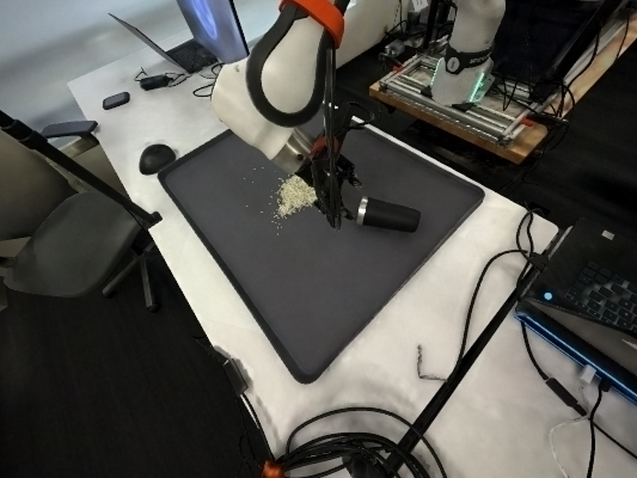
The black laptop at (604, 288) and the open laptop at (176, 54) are 1.897 m apart.
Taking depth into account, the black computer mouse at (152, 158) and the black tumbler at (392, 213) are 0.809 m apart.
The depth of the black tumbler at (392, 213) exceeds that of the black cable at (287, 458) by 0.132 m.
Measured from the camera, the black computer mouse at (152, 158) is 0.793 m away.
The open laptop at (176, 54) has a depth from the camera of 1.256 m.
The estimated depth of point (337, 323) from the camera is 0.475 m.
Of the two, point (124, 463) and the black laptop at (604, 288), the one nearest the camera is the black laptop at (604, 288).
